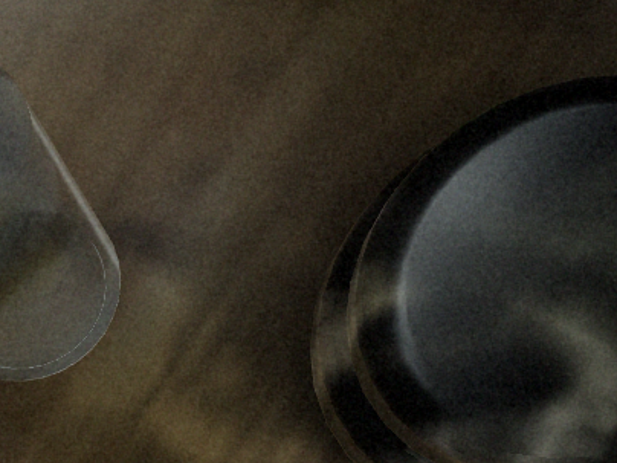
<question>The point at (101, 193) — depth? I need it in cm.</question>
<answer>75 cm</answer>
<question>In the actual world, the point at (17, 462) is how far from the point at (2, 413)? I need it in cm.</question>
<answer>1 cm</answer>
<question>In this image, is the point at (280, 408) over 140 cm away from the camera? Yes or no?</question>
<answer>no</answer>
<question>At what distance from the camera does the point at (2, 413) appear? I need it in cm.</question>
<answer>74 cm</answer>
<question>In this picture, how far from the camera is the point at (585, 101)? I need it in cm.</question>
<answer>69 cm</answer>
